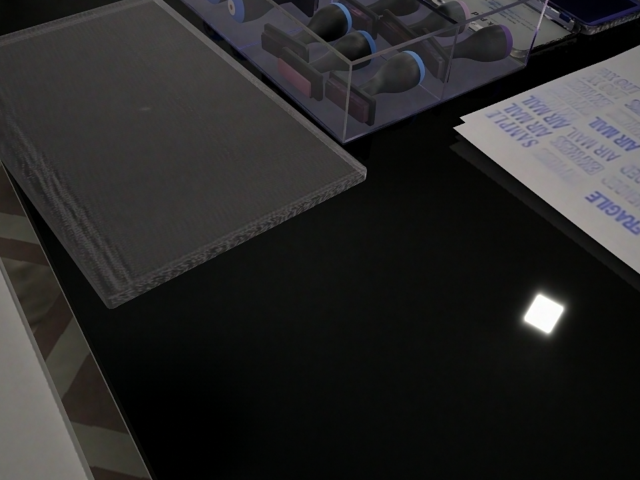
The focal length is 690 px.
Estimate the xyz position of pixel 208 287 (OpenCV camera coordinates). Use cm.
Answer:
(-5.2, 2.2, 32.1)

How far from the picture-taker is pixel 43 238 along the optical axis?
336mm

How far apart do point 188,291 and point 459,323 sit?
12.6 cm

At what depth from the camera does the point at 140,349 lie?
0.29 m

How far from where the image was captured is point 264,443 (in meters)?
0.27

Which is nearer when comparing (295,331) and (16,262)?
(295,331)

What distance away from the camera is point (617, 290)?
1.092 ft

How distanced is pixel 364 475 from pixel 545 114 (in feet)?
0.85

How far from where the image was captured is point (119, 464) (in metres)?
0.75

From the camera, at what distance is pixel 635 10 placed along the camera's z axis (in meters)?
0.51

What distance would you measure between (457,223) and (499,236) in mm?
23

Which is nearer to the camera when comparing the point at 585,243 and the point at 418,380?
the point at 418,380

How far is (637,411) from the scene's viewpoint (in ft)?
0.94

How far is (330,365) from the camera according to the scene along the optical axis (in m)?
0.29

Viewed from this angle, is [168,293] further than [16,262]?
No

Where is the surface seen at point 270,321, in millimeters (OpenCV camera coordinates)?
(-22, 37, 309)

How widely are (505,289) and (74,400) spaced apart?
625 millimetres

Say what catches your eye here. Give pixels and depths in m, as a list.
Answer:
- clear plastic lid (176,160): 0.370 m
